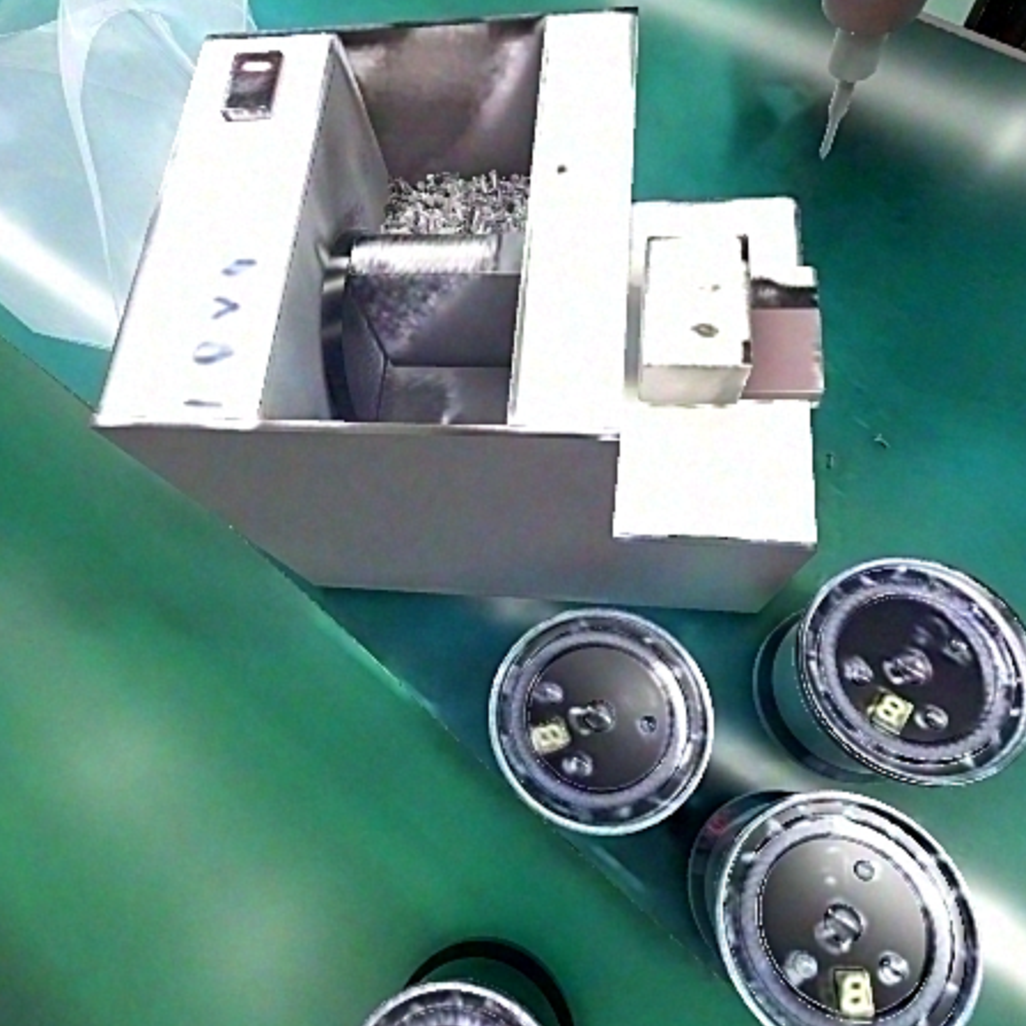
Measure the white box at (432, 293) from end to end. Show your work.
Actual span ≈ 21.6 cm
Endpoints: (133, 275), (819, 317)
Span in the image = √((819 − 133)² + (317 − 275)²) = 687 px
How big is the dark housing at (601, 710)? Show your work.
Actual span ≈ 7.2 cm
Endpoints: (601, 605), (601, 834)
Span in the image = 834 − 605 = 229 px
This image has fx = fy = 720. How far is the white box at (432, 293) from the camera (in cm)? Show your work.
Depth = focal length × actual span / span in the image = 720 × 21.6 / 687 = 22.6 cm
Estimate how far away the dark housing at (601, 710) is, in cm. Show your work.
Depth = focal length × actual span / span in the image = 720 × 7.2 / 229 = 22.6 cm
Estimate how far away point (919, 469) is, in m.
0.317
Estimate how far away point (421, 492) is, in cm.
20.8
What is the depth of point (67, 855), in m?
0.315
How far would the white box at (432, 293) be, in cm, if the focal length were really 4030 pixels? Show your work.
Depth = focal length × actual span / span in the image = 4030 × 21.6 / 687 = 126.7 cm
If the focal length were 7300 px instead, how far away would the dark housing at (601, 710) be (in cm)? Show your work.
Depth = focal length × actual span / span in the image = 7300 × 7.2 / 229 = 229.5 cm
